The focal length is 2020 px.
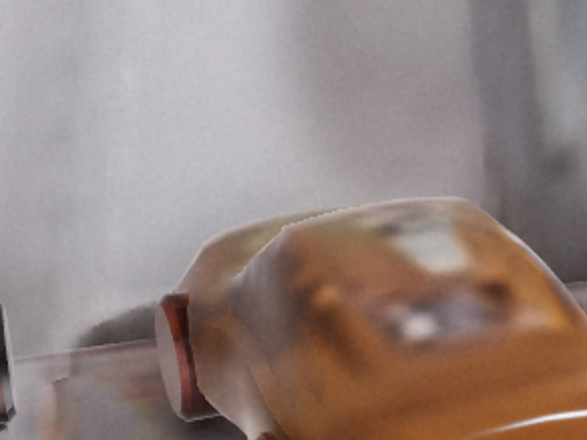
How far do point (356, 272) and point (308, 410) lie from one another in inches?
0.68

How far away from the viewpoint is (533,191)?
26.8 cm

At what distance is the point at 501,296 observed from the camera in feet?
0.646

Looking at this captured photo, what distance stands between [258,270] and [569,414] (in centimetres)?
4.5

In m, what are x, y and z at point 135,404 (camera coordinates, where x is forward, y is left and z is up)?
(0.245, 0.019, -0.022)

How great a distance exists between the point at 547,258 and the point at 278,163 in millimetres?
39

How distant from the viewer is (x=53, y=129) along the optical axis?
258mm

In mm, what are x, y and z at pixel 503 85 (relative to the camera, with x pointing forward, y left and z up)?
(263, -27, 18)

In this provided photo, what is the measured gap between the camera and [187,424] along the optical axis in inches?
9.36

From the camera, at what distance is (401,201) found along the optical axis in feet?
0.706

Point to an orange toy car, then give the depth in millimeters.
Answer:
(451, 386), 186 millimeters

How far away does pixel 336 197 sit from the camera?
0.265 meters

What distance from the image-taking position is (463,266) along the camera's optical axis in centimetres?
20.0

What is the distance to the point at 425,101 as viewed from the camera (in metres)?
0.262

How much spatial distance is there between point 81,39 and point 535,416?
0.313 ft
